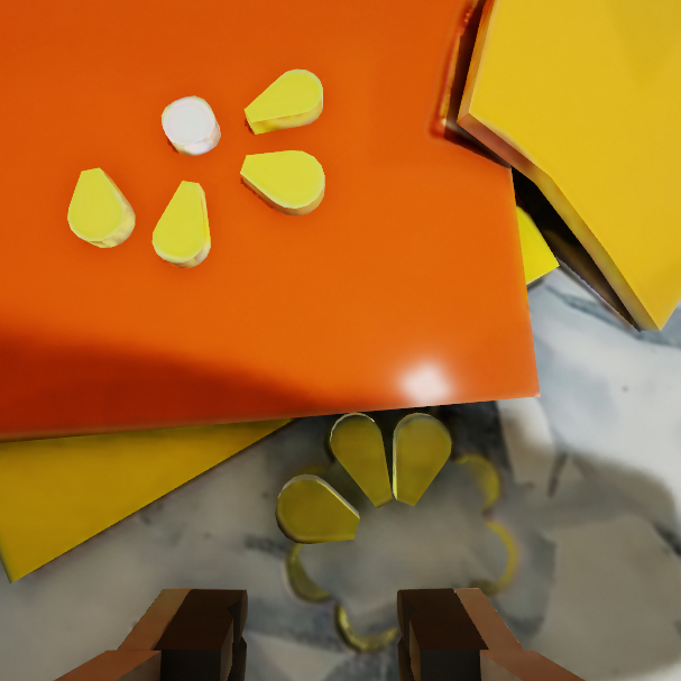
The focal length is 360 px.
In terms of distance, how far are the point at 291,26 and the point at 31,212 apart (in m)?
0.07

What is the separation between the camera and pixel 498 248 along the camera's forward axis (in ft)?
0.27

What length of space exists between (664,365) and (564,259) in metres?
0.04

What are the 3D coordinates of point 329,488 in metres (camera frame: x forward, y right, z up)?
(0.087, -0.003, -0.034)

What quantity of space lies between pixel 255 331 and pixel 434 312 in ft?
0.13

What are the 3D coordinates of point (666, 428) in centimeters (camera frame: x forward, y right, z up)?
(9.4, 8.0, -2.1)

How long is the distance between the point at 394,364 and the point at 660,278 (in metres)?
0.07

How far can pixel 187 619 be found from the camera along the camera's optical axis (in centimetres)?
5.8

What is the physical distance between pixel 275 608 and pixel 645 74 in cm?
15.1

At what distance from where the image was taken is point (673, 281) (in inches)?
3.56

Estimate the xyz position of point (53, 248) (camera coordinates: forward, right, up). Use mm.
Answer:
(77, -64, 21)

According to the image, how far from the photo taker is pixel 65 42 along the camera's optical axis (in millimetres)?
81

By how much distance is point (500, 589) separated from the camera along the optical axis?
0.09 metres

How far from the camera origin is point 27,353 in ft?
0.25

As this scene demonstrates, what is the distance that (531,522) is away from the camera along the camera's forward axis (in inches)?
3.58

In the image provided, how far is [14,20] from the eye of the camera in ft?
0.27

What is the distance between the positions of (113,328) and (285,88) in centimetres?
6.5

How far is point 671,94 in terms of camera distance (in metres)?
0.09
